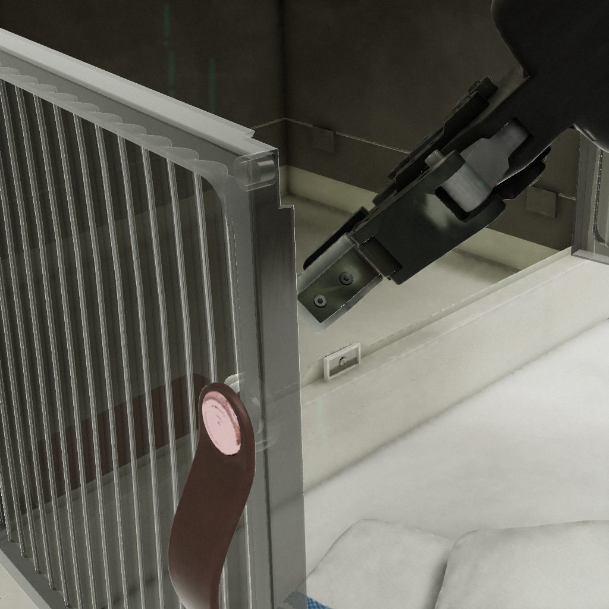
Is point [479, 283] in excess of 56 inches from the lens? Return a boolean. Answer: false
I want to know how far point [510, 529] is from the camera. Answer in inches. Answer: The camera is 18.2 inches from point [510, 529].
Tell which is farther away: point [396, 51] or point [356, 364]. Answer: Farther: point [396, 51]
